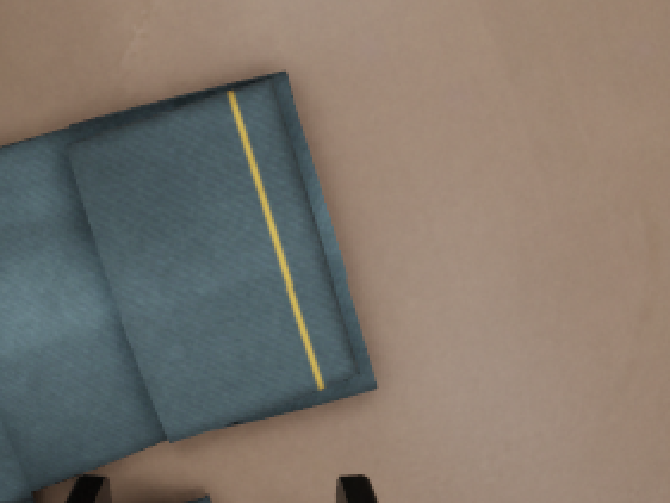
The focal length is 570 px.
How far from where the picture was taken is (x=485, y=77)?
0.748 ft

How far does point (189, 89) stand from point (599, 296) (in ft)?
0.673

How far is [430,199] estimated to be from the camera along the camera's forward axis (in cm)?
23.2

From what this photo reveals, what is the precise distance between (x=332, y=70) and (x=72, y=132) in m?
0.105

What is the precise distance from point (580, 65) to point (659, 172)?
0.067m

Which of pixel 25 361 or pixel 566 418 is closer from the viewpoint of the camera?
pixel 25 361

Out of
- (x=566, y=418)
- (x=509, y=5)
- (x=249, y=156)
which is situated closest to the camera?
(x=249, y=156)

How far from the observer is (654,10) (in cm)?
23.7

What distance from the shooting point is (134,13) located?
202 millimetres

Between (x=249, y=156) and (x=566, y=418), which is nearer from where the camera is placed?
(x=249, y=156)

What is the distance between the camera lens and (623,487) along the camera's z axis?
10.89 inches

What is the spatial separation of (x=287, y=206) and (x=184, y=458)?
120 millimetres

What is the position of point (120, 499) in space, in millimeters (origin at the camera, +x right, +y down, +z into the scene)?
(-93, 116, 233)

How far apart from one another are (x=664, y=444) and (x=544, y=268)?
14.1 cm

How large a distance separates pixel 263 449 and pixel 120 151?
138mm

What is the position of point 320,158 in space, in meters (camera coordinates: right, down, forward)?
(-0.005, -0.036, 0.222)

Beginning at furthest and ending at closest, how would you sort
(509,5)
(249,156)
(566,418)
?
(566,418)
(509,5)
(249,156)

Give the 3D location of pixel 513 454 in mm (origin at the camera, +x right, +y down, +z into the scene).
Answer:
(88, 98, 259)

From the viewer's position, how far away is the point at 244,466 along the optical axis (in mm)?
239

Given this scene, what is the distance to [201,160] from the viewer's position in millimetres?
202

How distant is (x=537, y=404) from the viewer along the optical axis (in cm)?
25.6

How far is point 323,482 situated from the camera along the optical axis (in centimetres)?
24.6
